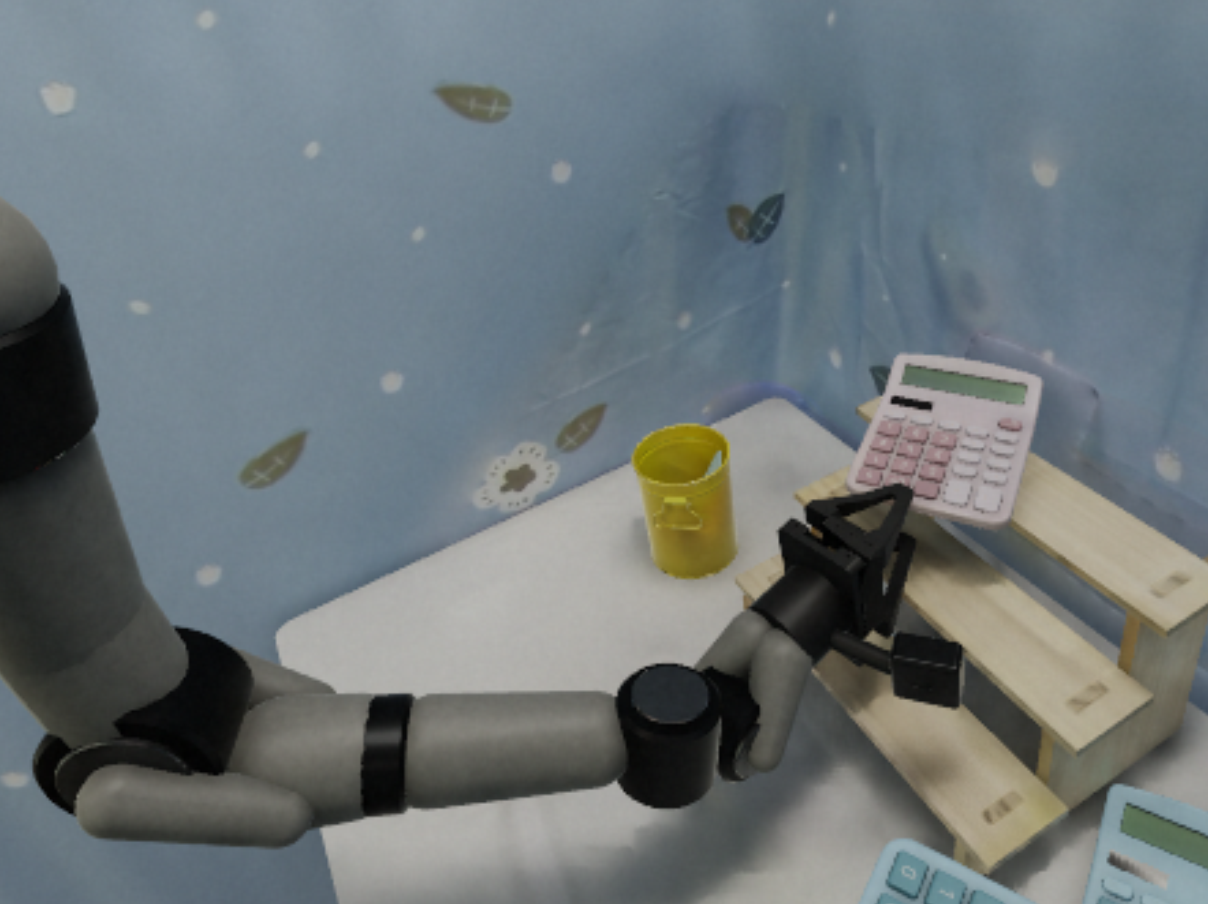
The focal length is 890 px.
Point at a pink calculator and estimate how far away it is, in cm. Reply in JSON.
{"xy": [952, 441], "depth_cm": 68.9}
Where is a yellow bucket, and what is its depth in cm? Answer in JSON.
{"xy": [684, 525], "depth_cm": 82.8}
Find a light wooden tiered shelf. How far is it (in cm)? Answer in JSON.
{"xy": [1004, 804], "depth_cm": 58.4}
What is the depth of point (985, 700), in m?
0.714
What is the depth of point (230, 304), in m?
0.749
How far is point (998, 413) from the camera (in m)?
0.704
